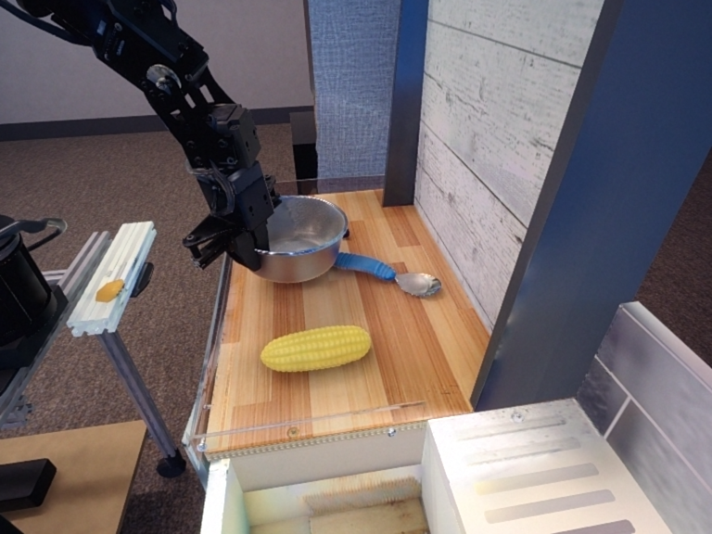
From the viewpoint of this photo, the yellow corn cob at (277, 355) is 318 millimeters away.
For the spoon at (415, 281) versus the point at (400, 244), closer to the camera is the spoon at (415, 281).
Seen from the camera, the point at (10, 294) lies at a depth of 330 millimeters.
